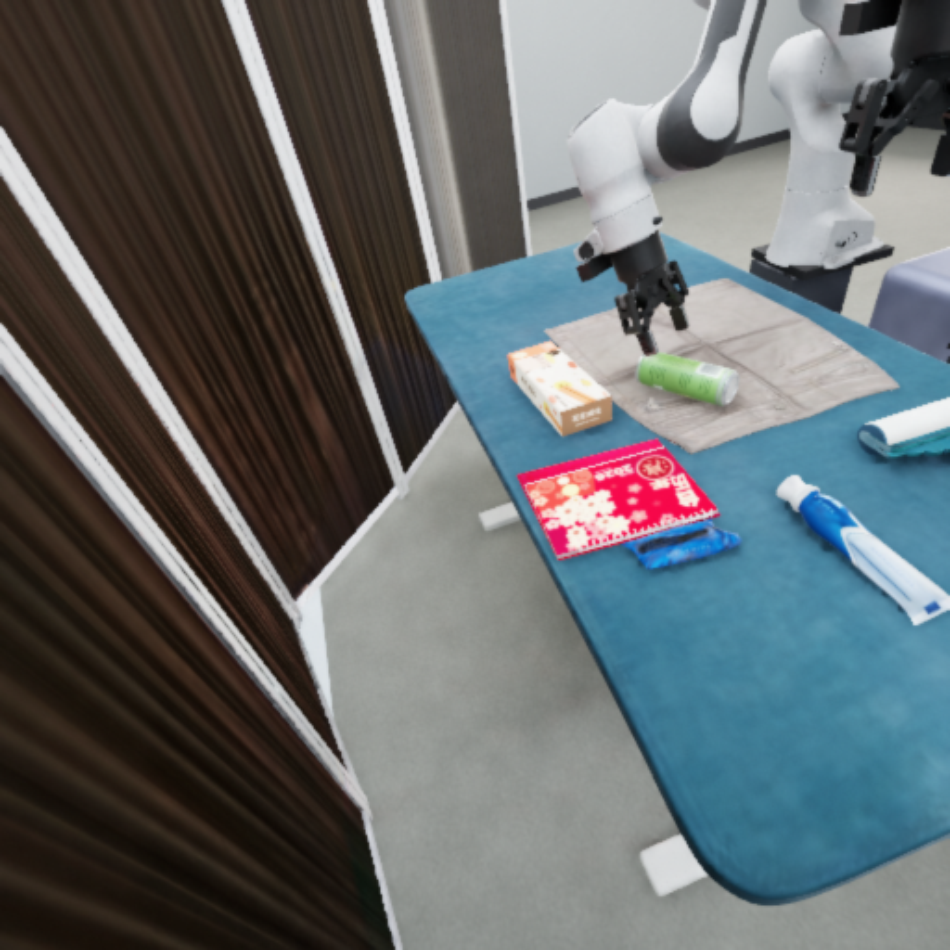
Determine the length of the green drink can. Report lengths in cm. Approx. 15.4 cm
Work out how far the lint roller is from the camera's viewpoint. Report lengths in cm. Approx. 69.9 cm
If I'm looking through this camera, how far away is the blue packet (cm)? Approx. 64.1 cm
